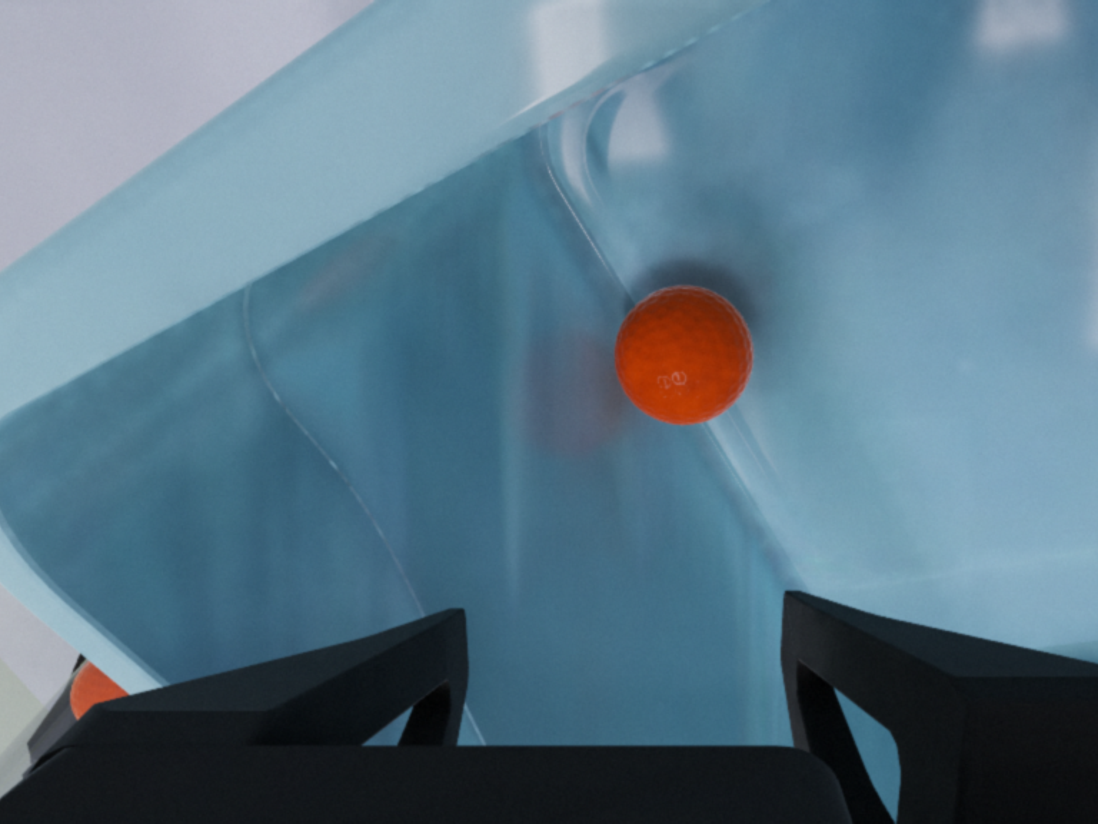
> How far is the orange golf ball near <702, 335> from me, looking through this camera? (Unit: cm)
Somewhere near 25.2 centimeters.
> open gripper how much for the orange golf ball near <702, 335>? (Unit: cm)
I'd put it at 4.2 centimeters.
